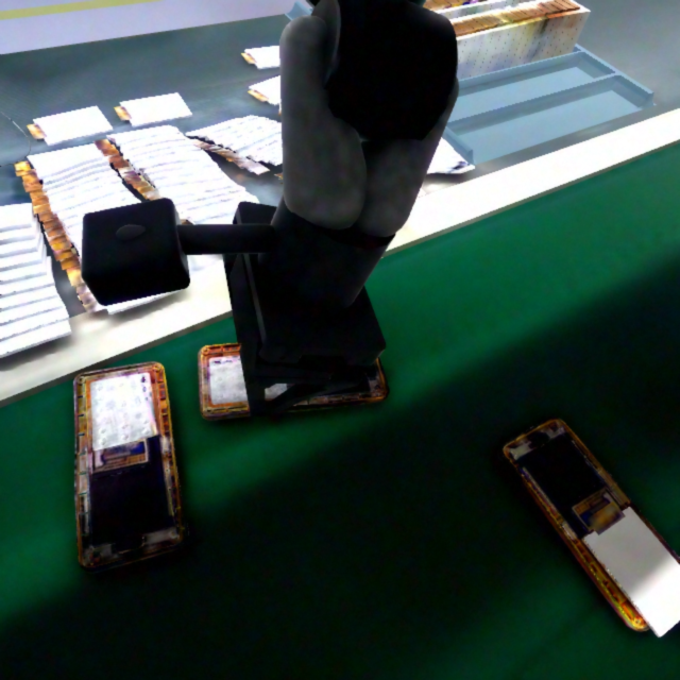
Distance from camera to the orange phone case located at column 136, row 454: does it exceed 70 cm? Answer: No.
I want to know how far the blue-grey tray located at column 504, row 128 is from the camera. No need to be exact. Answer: 58 cm.
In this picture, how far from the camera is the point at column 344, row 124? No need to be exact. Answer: 22 cm.
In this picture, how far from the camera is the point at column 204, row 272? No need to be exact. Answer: 41 cm.
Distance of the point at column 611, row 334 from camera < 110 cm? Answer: Yes.
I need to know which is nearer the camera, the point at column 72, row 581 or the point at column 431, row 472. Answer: The point at column 72, row 581.
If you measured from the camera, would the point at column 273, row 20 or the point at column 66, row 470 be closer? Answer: The point at column 66, row 470.
